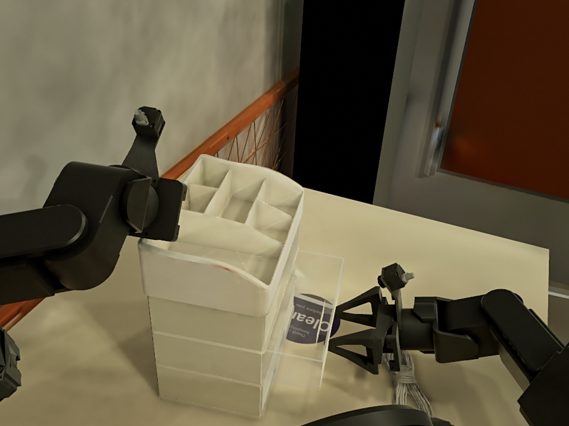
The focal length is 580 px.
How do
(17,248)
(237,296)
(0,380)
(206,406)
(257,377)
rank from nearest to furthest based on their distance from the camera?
(0,380) < (17,248) < (237,296) < (257,377) < (206,406)

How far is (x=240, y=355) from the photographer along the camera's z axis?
0.724m

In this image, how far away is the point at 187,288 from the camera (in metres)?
0.676

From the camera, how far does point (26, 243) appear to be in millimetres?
471

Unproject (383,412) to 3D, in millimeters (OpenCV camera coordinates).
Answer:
(49, 98, 283)

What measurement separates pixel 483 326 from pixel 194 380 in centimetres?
38.2

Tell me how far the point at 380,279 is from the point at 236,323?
194mm

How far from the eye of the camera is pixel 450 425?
34.0cm

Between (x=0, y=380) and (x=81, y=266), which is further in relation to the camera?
(x=81, y=266)

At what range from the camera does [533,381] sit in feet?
2.022

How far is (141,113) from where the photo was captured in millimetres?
604

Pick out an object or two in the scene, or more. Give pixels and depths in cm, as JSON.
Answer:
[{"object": "white drawer organizer", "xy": [229, 348], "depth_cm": 72.1}]

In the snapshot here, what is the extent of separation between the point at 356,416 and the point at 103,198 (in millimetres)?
319

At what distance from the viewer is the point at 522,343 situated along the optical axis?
65.8 cm

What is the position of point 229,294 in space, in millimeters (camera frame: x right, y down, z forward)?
(-64, 94, 667)

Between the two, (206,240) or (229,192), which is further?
(229,192)

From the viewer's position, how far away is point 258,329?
69.2cm

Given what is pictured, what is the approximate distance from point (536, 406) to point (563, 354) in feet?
0.203
